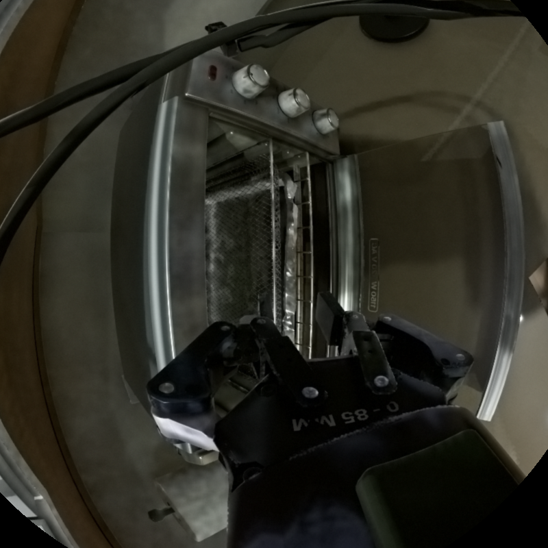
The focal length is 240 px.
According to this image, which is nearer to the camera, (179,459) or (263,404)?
(263,404)

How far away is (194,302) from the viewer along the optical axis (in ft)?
0.635

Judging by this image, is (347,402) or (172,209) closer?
(347,402)

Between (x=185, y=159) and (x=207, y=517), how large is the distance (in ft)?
1.464

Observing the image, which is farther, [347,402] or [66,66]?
[66,66]

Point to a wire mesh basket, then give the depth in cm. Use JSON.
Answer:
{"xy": [273, 269], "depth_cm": 25.5}

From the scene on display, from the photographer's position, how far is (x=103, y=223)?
0.572 meters

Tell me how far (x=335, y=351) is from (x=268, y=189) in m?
0.258

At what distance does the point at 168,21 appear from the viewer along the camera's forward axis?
0.238m

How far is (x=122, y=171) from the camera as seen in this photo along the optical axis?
0.892 feet

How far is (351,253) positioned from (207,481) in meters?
0.399

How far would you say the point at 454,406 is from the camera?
4.0 centimetres

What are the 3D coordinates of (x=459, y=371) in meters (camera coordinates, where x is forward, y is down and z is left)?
(0.079, 0.044, -0.081)

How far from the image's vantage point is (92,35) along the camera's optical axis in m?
0.183

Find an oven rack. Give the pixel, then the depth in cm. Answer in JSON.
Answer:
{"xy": [312, 262], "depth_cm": 29.8}

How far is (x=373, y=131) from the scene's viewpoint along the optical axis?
0.308 metres

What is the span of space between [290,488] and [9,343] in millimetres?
350

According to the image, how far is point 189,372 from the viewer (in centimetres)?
8.2

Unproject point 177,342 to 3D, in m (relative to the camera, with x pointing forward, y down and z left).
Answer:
(0.184, 0.057, 0.078)
